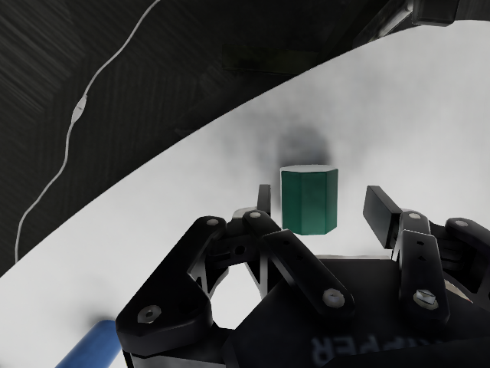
How far am I from point x=237, y=197, measured at the fingertips, in centimetres? Number only. -> 6.3
How far am I from point x=377, y=135, measured at the fingertips, in centimetres? Number only. -> 7.0
How far am I from point x=51, y=299, measured at the fingertips, in centimetres? Number only. -> 22.3
